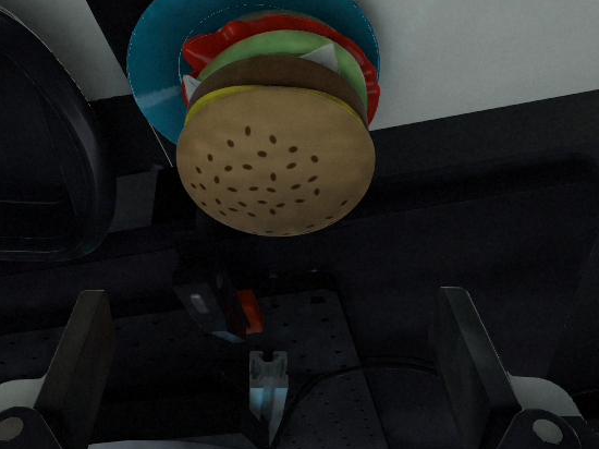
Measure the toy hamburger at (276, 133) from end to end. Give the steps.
Physical size ≈ 7.7 cm
Edge pixels: (271, 236), (284, 9)
Apparent size = √((284 − 271)² + (236 − 9)²) = 227 px
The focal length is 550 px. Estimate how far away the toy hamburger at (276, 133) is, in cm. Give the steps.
Distance = focal length × physical size ÷ apparent size = 550 × 7.7 ÷ 227 = 18.7 cm
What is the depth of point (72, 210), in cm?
27.9
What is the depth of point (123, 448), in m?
0.371
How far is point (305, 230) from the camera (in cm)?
19.6
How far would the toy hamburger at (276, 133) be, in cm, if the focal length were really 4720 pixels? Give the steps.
Distance = focal length × physical size ÷ apparent size = 4720 × 7.7 ÷ 227 = 160.1 cm
